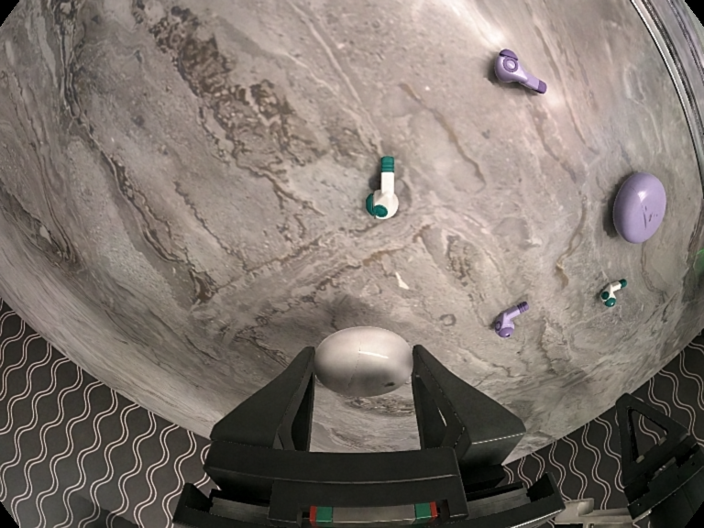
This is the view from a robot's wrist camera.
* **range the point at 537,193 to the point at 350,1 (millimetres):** 139
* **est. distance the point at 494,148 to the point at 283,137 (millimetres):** 106
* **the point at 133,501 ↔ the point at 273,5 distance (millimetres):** 623
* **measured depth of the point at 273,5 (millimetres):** 93
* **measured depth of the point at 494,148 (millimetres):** 128
